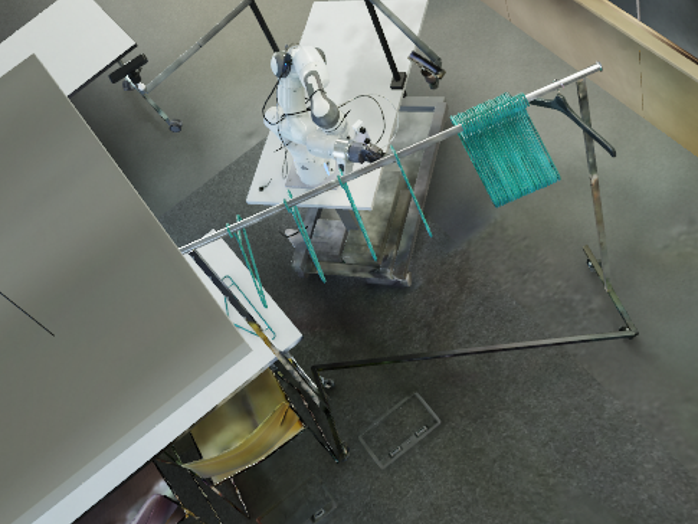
How far is the spot at pixel (102, 474) from me, looking through this camera? [cm] Answer in JSON.
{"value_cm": 375}
Distance between the metal clothing rack seen at (216, 279) and the yellow chair seen at (246, 423) please
[cm] Answer in JSON.
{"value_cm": 103}
which one closer to camera, the yellow chair seen at (246, 423) or the metal clothing rack seen at (216, 279)? Answer in JSON.
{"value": "metal clothing rack"}
Can you tell if the spot at pixel (397, 487) is more than 600 centimeters away from the camera? Answer in JSON.
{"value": false}
